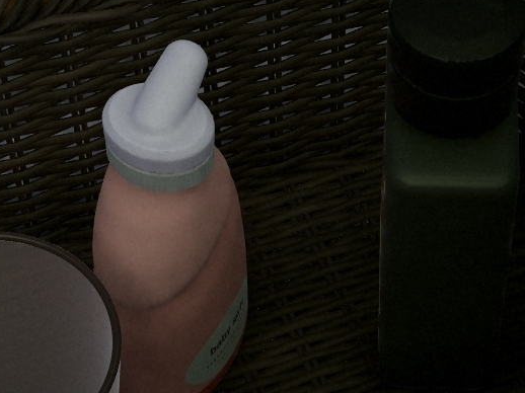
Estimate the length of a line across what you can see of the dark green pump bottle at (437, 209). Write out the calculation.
Physical span ≈ 3.4 cm
Opposite edges: (381, 208), (514, 212)
Apparent span = √((514 − 381)² + (212 − 208)²) = 133 px
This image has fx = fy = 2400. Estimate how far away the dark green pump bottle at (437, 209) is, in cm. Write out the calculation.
Depth = focal length × physical span / apparent span = 2400 × 3.4 / 133 = 61.4 cm
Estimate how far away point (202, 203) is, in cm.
62.2
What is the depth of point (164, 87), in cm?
60.6
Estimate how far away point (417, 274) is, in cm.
63.6
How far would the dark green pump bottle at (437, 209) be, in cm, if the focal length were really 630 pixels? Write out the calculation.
Depth = focal length × physical span / apparent span = 630 × 3.4 / 133 = 16.1 cm
